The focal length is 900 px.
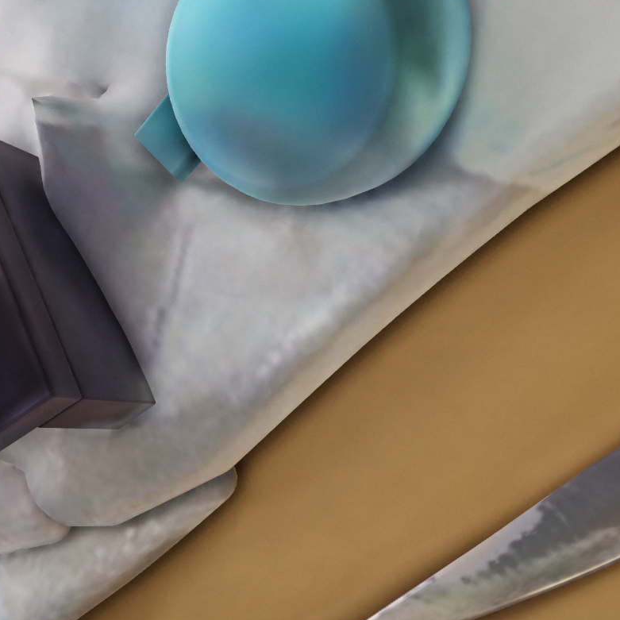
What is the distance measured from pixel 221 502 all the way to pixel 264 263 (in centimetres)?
6.0

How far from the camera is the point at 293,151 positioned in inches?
7.01

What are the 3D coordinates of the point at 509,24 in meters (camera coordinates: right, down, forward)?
(0.043, -0.061, 0.192)

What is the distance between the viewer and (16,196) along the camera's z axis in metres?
0.206

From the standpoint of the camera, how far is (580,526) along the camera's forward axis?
0.188 m

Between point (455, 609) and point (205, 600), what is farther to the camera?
point (205, 600)

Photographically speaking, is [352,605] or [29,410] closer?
[29,410]

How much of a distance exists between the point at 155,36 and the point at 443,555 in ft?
0.455

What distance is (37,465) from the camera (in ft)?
0.730

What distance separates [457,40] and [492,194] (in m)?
0.034

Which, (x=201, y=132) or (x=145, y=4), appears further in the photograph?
(x=145, y=4)

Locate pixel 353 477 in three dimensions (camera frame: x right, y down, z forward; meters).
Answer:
(0.010, 0.039, 0.211)

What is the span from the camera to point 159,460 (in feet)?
0.683

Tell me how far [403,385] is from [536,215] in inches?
1.92

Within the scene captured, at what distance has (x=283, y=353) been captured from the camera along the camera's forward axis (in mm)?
197

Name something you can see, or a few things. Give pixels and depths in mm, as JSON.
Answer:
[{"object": "silver utensil", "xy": [513, 560], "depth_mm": 191}]

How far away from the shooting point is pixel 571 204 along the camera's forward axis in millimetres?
201

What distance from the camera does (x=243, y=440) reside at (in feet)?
0.672
